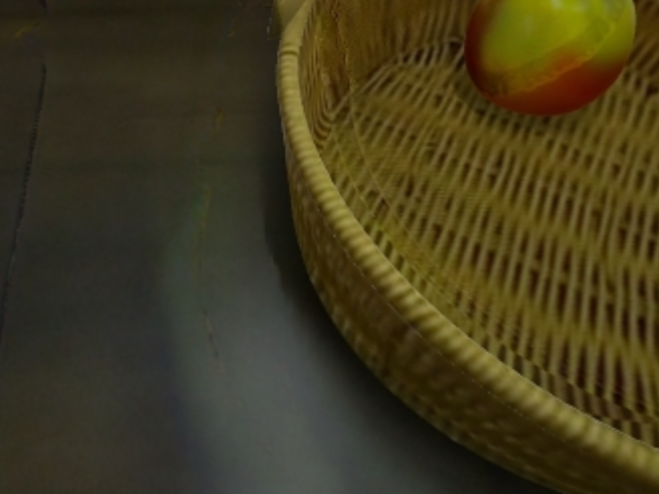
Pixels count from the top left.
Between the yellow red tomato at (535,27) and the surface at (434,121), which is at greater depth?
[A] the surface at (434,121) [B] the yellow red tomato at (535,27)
[A]
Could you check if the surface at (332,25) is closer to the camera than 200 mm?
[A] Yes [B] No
[B]
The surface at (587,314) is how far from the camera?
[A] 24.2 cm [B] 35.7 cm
[A]
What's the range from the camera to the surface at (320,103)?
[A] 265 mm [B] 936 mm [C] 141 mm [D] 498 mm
[A]
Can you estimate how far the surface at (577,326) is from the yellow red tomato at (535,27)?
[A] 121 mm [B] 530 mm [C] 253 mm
[A]
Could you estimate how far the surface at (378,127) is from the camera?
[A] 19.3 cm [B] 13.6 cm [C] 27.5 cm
[C]
